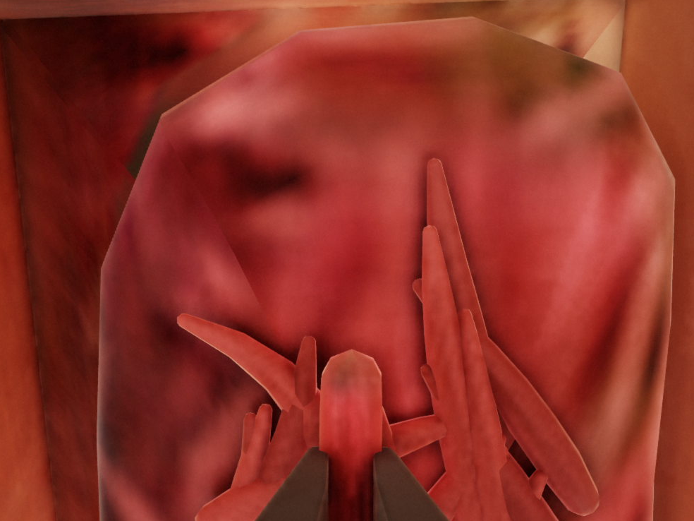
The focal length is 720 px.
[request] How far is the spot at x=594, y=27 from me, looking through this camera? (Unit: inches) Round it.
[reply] 8 in
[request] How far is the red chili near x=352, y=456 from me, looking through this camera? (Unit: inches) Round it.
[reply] 4 in
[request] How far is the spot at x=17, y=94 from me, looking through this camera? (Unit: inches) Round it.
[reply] 8 in
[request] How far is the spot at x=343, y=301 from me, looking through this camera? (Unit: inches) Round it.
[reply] 5 in
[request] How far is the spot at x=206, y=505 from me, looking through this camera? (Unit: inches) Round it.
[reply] 6 in
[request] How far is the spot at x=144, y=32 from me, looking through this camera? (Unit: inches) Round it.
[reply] 8 in
